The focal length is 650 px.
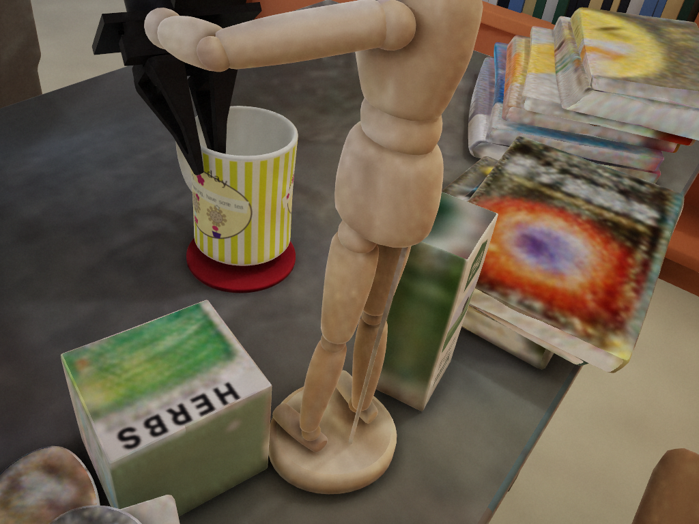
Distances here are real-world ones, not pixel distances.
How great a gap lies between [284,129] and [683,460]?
63.8 cm

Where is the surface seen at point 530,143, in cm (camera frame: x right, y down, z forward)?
(16.9, -11.1, 61.5)

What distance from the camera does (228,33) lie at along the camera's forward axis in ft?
0.697

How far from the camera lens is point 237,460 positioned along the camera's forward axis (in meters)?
0.355

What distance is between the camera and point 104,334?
17.60 inches

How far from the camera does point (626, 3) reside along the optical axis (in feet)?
5.253

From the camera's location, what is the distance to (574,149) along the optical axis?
66.4 centimetres

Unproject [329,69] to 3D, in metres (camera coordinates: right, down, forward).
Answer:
(-0.025, -0.244, 0.828)

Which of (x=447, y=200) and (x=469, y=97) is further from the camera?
(x=469, y=97)

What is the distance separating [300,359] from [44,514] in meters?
0.178

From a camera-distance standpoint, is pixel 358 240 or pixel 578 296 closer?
pixel 358 240

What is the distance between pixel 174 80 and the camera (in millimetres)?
412

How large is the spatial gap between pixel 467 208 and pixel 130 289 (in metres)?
0.259

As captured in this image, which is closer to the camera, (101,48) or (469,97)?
(101,48)

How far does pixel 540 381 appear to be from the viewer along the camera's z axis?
0.457m

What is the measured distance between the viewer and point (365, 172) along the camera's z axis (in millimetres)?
256

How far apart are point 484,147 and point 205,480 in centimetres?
46.1
